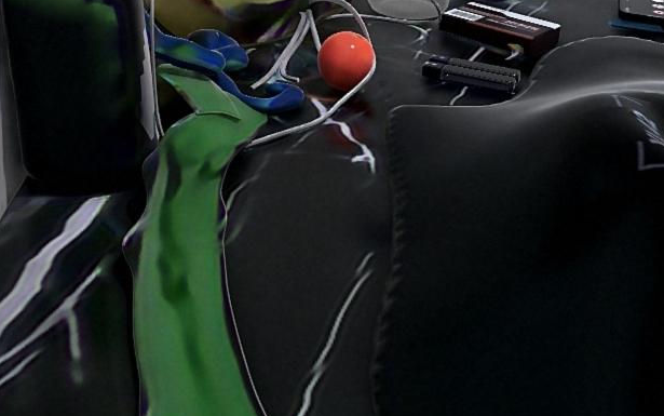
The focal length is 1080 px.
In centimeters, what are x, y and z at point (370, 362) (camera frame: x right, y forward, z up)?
(2.0, 54.0, -7.7)

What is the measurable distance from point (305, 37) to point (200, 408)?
19.86 inches

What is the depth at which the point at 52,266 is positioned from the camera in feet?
2.00

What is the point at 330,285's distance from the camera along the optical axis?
60.3 cm

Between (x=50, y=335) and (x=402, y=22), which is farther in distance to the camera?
(x=402, y=22)

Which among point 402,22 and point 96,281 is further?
point 402,22

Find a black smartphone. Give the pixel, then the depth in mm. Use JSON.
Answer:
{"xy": [648, 5], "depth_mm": 1026}

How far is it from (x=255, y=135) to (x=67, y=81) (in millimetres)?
151

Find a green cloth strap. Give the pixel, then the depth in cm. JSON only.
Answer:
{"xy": [184, 404], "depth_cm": 49.7}

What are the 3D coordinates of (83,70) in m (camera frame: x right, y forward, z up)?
(-0.145, 0.640, 0.081)

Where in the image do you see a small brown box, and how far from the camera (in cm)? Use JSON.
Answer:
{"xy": [533, 35], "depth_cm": 91.9}

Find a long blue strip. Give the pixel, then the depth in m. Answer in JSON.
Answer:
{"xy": [222, 52], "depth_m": 0.829}

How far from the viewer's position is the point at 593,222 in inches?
21.17

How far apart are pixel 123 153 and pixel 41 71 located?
6.9cm

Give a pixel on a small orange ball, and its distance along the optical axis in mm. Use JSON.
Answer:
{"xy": [348, 69], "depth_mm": 811}

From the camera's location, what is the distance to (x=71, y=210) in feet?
2.17

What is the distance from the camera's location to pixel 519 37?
916mm

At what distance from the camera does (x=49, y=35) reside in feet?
2.07

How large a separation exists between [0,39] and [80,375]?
8.94 inches

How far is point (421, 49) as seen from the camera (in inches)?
36.48

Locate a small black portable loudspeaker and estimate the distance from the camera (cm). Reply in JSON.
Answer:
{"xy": [90, 101], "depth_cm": 64.9}

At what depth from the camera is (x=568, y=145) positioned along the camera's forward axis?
595 millimetres

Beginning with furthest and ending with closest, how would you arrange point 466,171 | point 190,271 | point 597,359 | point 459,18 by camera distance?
point 459,18 > point 466,171 > point 190,271 > point 597,359
